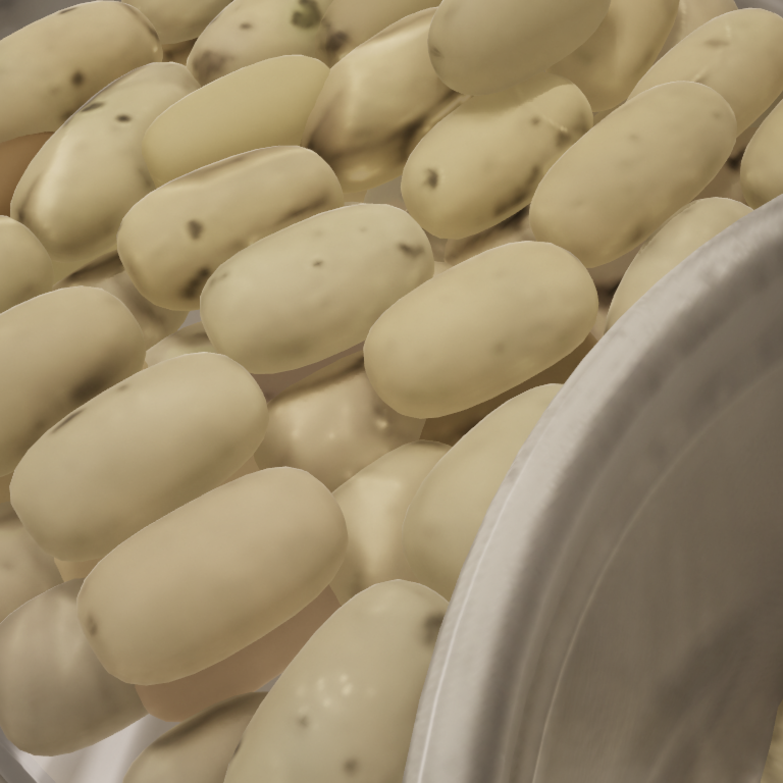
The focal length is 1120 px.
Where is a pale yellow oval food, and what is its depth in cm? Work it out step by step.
Pixel: (261, 571)
Opposite edges: (91, 648), (337, 503)
Size in pixels = sqrt((337 - 91)**2 + (648 - 503)**2) = 286 px
True size ~ 5.2 cm
Distance = focal length * true size / size in pixels = 1120 * 5.2 / 286 = 20.4 cm
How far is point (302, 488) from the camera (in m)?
0.216
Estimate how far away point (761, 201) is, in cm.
28.0
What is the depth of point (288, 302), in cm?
23.7
